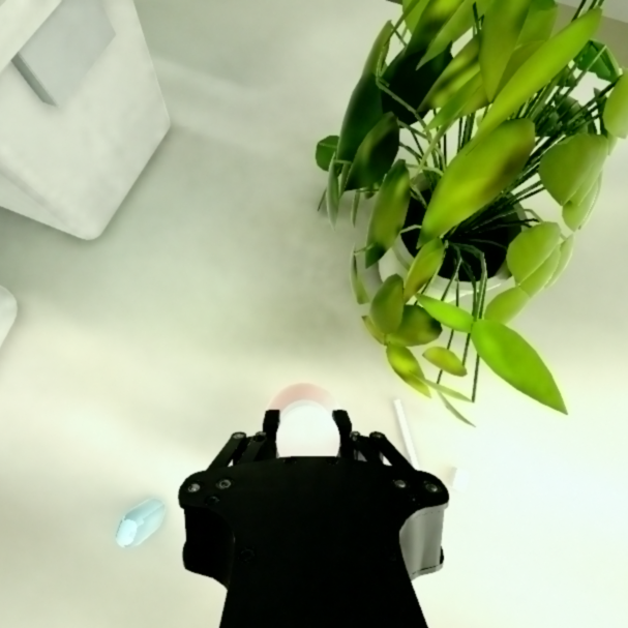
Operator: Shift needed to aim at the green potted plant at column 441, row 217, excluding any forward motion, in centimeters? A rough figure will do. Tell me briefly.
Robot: That's 10 centimetres to the right and 12 centimetres up.
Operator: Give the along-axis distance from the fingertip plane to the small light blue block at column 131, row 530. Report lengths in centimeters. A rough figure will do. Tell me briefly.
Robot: 10 centimetres in the pointing direction.
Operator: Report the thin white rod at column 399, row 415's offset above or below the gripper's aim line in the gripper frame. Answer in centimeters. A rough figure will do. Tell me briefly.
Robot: The gripper should go 9 centimetres down.
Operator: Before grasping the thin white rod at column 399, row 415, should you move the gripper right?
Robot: Yep
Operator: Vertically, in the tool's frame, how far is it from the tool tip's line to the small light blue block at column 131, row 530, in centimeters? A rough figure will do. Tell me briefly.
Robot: It's 16 centimetres down.
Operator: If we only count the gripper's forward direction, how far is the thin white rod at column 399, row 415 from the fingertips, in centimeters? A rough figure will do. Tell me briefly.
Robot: Something like 20 centimetres.
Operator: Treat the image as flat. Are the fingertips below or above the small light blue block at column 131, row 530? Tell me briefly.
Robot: In the image, the fingertips are above the small light blue block at column 131, row 530.
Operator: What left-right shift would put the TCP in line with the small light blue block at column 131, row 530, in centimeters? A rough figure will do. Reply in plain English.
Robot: Roughly 16 centimetres to the left for the small light blue block at column 131, row 530.
